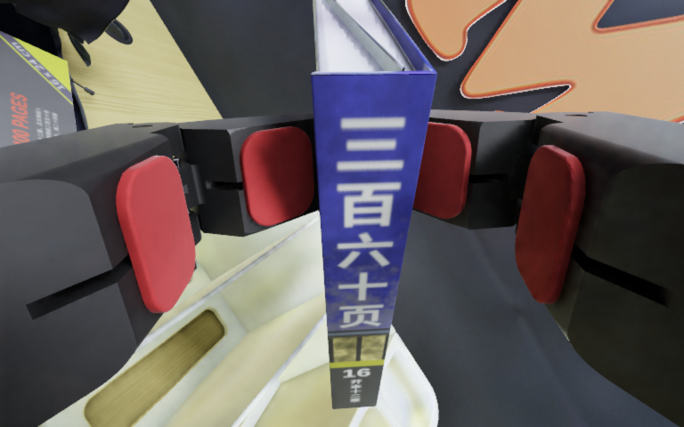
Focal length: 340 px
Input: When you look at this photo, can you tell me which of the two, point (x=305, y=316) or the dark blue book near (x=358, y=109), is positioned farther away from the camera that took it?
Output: That would be point (x=305, y=316).
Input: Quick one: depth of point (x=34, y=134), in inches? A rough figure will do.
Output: Looks like 13 in.
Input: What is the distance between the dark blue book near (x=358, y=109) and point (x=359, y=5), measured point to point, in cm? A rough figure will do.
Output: Straight line: 11 cm.
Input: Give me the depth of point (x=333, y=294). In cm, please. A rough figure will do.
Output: Approximately 15 cm.
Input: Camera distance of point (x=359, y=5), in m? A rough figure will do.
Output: Looks like 0.16 m.
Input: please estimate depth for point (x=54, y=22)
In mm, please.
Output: Roughly 358 mm.
